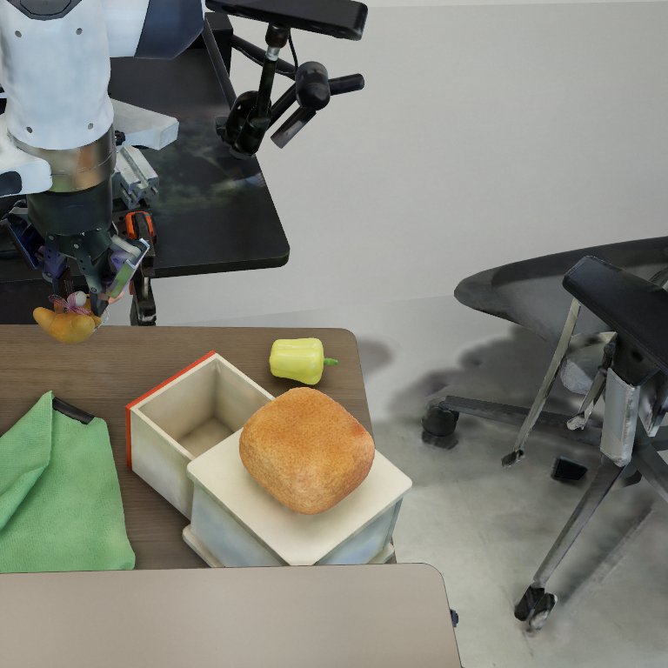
Depth order question: does the orange plush toy @ (80, 324) come after point (42, 127) going away from the camera? True or false?
True.
Depth order question: does the puffy orange square @ (292, 434) come after the yellow pepper @ (295, 365) going away from the camera? True or false?
False.
Depth order question: does point (110, 254) come after point (450, 170) going away from the camera? True or false?
False.
Depth order question: does point (151, 334) come after point (509, 187) going away from the camera? True or false?
False.
Depth order question: does point (292, 121) come after point (440, 176) going away from the camera? True or false?
False.
distance the puffy orange square @ (292, 434) and point (440, 176)
A rough figure will do.
185 centimeters.
